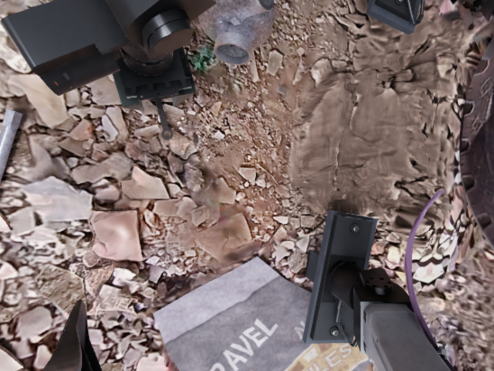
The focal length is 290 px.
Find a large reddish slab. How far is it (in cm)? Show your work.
Location: (125, 226)
Edges: (115, 210), (116, 258)
Apparent size = √((116 - 115)² + (258 - 210)²) = 48 px
Physical size ≈ 7.6 cm
Depth = focal length · physical size / apparent size = 290 · 7.6 / 48 = 45.9 cm
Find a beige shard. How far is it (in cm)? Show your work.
Location: (140, 180)
Edges: (145, 170), (145, 198)
Apparent size = 198 - 170 = 28 px
Physical size ≈ 4.3 cm
Depth = focal length · physical size / apparent size = 290 · 4.3 / 28 = 44.5 cm
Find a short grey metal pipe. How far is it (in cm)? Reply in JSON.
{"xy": [13, 119], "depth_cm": 38.7}
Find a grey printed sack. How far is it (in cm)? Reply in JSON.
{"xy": [224, 348], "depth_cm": 50.7}
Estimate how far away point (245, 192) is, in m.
0.527
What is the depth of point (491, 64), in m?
0.589
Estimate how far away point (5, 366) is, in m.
0.403
